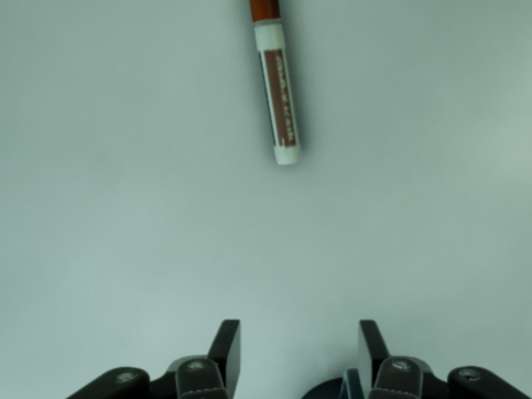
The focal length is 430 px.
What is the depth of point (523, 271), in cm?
33.4
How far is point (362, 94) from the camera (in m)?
0.293
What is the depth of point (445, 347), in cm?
35.6
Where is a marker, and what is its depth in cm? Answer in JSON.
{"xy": [269, 41], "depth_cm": 26.4}
